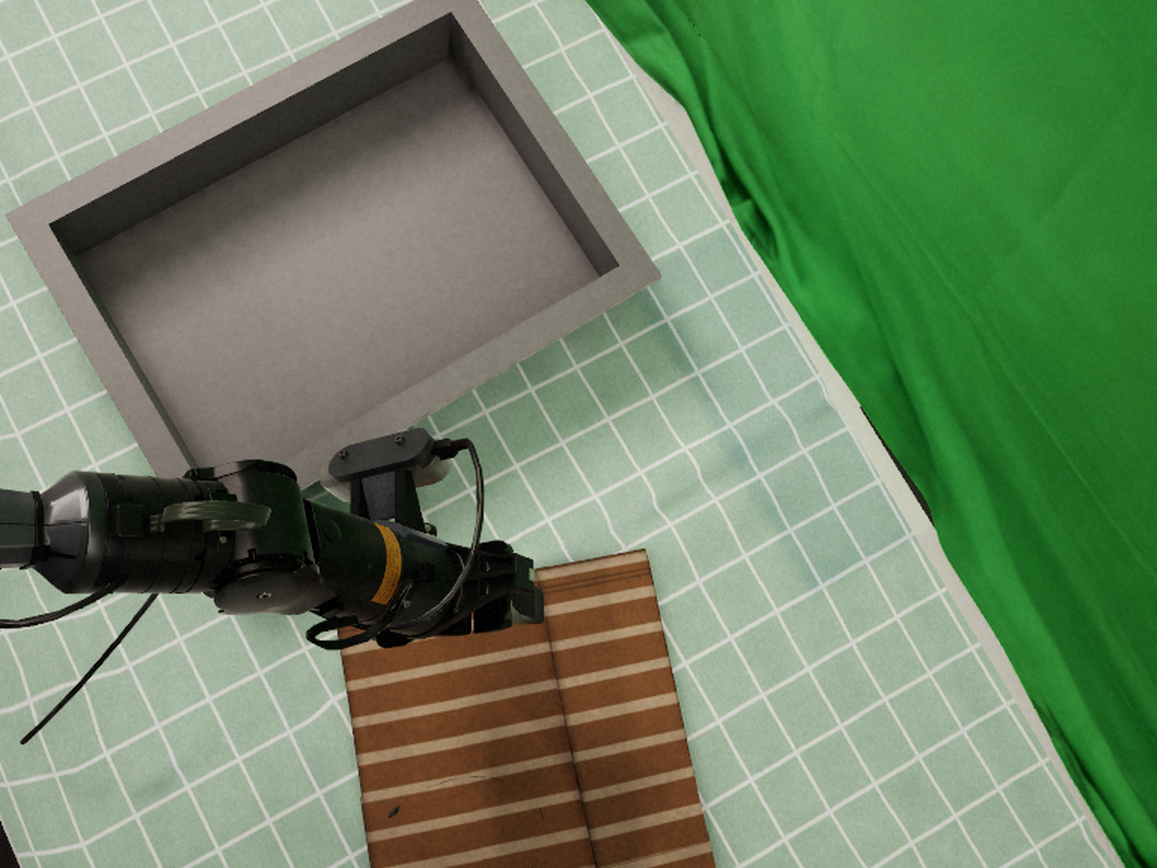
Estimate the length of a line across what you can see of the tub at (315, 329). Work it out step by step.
Physical size: about 37.3 cm
Edges: (102, 381), (557, 118)
Size in the image = sqrt((557 - 102)^2 + (381 - 118)^2) = 526 px
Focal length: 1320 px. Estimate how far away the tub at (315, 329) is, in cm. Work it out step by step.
Distance = focal length * physical size / size in the image = 1320 * 37.3 / 526 = 93.6 cm
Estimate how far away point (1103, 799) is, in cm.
94.8
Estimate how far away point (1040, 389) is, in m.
0.83
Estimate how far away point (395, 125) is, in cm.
103.3
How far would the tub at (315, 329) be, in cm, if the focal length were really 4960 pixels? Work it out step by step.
Distance = focal length * physical size / size in the image = 4960 * 37.3 / 526 = 351.7 cm
